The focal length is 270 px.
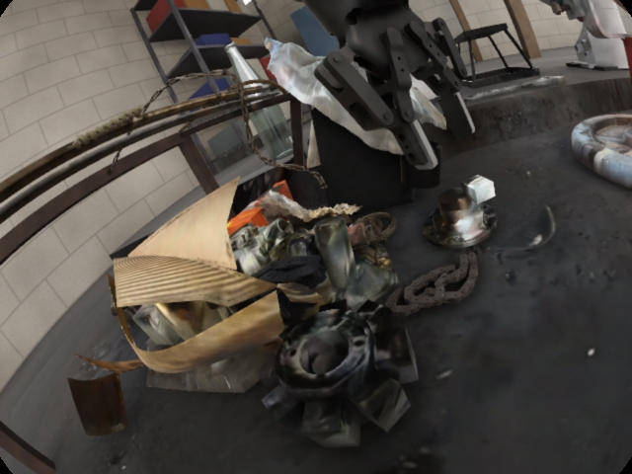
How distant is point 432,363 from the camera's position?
124mm

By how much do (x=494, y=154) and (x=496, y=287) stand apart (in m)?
0.244

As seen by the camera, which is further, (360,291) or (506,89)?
(506,89)

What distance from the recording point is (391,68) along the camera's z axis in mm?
146

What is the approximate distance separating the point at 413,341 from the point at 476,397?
0.177 feet

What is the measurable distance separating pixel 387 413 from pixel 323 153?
27.5 cm

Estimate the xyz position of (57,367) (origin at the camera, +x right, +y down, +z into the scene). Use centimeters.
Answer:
(-60.0, 30.4, 35.0)

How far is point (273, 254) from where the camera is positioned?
0.234m

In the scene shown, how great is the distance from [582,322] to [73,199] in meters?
0.493

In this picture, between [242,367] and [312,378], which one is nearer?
[312,378]

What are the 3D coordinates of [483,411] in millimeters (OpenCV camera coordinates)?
(78, 81, 87)

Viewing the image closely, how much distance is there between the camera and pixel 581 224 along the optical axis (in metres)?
0.132

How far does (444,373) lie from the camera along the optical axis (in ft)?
0.378

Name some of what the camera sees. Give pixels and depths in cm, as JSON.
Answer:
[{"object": "rusty chain", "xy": [434, 296], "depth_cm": 15.3}, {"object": "round metal flange", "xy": [468, 205], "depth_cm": 18.9}, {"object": "corrugated cardboard", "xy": [201, 243], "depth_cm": 11.4}]

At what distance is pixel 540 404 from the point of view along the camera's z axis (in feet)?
0.236

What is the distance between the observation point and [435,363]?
0.123 metres

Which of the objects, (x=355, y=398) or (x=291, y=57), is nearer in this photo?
(x=355, y=398)

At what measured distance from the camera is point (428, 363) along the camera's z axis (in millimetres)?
126
